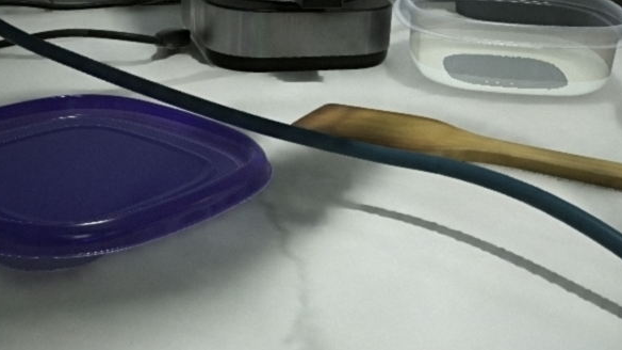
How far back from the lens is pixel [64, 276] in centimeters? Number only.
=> 35.8
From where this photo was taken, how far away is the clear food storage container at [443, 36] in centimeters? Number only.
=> 59.6
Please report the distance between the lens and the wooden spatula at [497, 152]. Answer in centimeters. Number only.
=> 49.1
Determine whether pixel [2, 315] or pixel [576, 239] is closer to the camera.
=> pixel [2, 315]
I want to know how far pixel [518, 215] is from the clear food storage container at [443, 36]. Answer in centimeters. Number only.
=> 19.6
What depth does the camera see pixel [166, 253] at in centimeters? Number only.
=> 38.1
